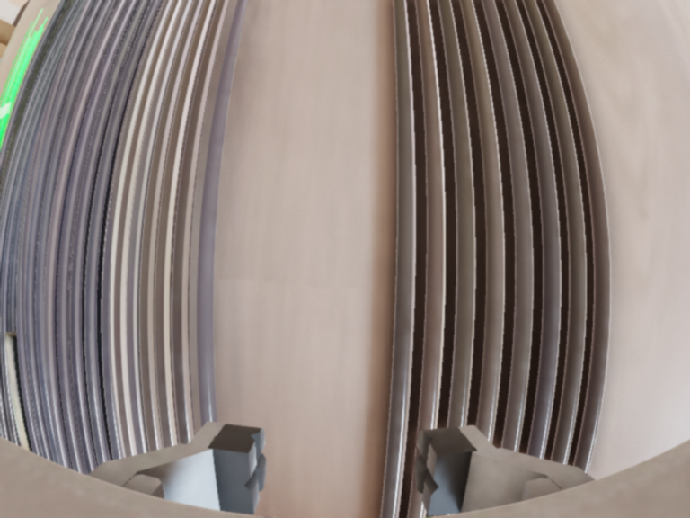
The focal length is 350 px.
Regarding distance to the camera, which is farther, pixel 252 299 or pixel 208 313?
pixel 252 299

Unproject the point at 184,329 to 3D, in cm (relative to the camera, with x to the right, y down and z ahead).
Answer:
(-8.6, 3.8, 17.1)

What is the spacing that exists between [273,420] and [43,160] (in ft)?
0.95

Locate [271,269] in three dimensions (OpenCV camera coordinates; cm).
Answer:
(-4.3, 0.6, 20.3)

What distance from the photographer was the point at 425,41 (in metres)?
0.18

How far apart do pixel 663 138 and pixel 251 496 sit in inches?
10.58

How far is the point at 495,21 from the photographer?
0.548 ft

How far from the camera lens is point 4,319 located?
9.40 inches

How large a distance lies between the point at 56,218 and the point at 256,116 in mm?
180

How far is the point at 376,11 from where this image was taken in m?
0.20

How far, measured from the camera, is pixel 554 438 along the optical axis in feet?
0.51

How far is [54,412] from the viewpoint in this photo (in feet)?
0.63

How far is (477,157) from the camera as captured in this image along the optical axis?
0.18m

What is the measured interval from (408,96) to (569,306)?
0.472ft

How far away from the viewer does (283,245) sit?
202 millimetres

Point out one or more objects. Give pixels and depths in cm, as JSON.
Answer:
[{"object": "thin rod", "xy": [163, 373], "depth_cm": 17.3}]

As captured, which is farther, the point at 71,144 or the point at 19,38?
the point at 19,38

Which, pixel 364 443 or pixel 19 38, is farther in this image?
pixel 19 38
